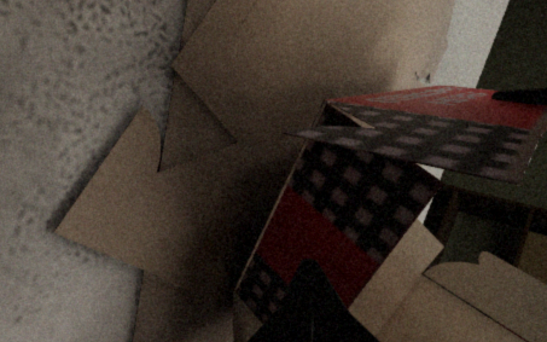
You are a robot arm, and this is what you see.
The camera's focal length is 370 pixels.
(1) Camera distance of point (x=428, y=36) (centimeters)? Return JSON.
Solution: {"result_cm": 40}
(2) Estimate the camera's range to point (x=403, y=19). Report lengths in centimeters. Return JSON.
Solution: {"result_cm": 34}
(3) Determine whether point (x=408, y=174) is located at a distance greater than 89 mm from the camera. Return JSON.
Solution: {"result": true}
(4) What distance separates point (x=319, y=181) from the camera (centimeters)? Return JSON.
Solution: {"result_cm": 17}
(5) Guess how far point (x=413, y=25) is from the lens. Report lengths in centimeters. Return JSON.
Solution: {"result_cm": 36}
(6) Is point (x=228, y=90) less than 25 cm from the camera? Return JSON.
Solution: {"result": true}
